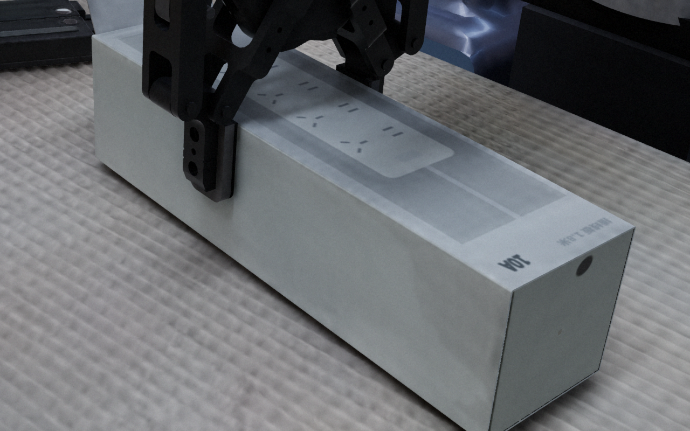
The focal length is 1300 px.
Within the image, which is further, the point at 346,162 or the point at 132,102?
the point at 132,102

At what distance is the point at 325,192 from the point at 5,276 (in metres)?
0.15

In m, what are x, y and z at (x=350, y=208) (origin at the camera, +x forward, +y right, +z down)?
(0.497, 0.002, -0.003)

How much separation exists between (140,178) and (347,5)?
0.14m

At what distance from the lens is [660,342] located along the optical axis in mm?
554

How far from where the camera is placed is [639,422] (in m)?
0.51

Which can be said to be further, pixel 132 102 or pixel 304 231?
pixel 132 102

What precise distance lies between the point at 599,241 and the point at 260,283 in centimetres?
15.6

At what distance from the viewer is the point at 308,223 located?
519 mm

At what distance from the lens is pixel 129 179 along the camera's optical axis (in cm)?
61.4

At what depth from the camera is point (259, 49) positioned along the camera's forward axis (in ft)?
1.69

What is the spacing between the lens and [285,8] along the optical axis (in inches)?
20.23

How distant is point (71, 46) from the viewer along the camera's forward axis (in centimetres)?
72.7

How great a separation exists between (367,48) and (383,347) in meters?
0.14

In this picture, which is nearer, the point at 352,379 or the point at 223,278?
the point at 352,379

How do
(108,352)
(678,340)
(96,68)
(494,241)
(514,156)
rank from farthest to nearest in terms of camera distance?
(514,156), (96,68), (678,340), (108,352), (494,241)

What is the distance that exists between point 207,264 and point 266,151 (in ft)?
0.24

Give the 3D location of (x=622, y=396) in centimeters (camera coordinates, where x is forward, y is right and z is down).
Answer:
(51.9, 11.0, 7.2)

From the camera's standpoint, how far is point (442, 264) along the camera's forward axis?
46.7 cm

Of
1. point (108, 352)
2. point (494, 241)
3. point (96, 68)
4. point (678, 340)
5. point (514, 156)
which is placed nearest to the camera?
point (494, 241)

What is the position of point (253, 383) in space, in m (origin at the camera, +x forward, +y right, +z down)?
(0.502, -0.035, 0.065)

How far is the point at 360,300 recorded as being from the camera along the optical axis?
0.51 metres

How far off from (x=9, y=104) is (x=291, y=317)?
233 millimetres
